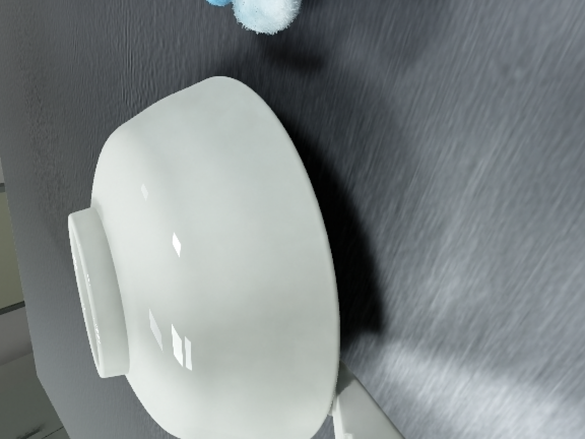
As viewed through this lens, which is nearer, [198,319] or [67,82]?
[198,319]

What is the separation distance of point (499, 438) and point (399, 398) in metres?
0.032

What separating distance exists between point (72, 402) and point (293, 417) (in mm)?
533

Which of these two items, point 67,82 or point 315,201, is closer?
point 315,201

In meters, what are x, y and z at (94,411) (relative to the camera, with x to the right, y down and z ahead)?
(-0.220, 0.213, 0.450)

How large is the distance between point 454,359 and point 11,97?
421 mm

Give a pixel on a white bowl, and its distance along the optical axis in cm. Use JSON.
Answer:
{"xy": [214, 207], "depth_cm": 10.0}

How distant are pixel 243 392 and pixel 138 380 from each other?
37 mm

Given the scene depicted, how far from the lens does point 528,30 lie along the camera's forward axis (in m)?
0.089

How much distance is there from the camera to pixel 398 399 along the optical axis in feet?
0.463

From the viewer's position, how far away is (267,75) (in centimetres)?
14.5

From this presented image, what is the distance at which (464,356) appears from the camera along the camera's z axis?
0.120 meters

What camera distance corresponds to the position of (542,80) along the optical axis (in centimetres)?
9.0

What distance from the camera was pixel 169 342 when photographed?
101mm

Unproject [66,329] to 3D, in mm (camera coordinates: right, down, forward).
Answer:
(-250, 122, 447)

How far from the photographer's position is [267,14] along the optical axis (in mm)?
106

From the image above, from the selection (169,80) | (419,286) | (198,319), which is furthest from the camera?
(169,80)

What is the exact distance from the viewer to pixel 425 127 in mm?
110
